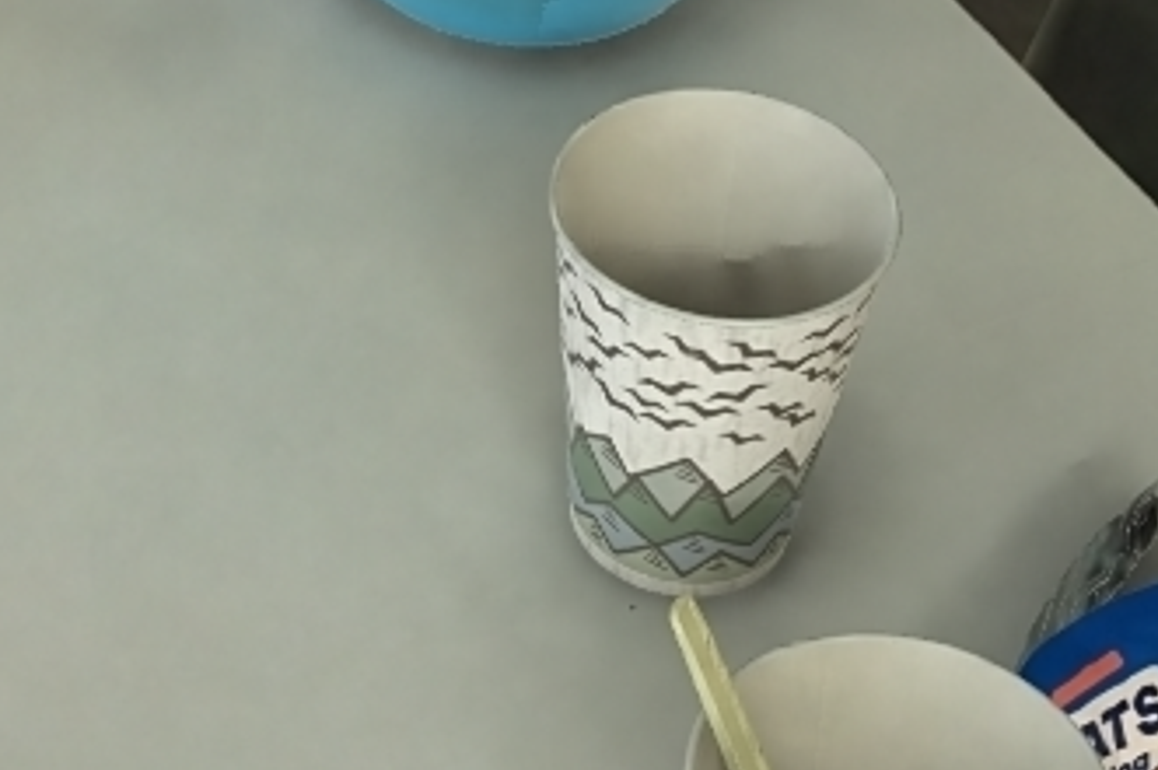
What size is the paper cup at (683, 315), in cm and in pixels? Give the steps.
Physical size ~ 13.2 cm
Opposite edges: (594, 555), (767, 94)
Apparent size = sqrt((767 - 594)**2 + (555 - 94)**2) = 492 px
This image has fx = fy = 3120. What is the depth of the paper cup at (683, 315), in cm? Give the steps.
Depth = focal length * physical size / apparent size = 3120 * 13.2 / 492 = 83.7 cm
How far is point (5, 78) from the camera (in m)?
0.999
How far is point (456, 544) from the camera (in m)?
0.844
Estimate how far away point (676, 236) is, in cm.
83.9
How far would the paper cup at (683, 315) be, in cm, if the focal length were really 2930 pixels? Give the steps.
Depth = focal length * physical size / apparent size = 2930 * 13.2 / 492 = 78.6 cm
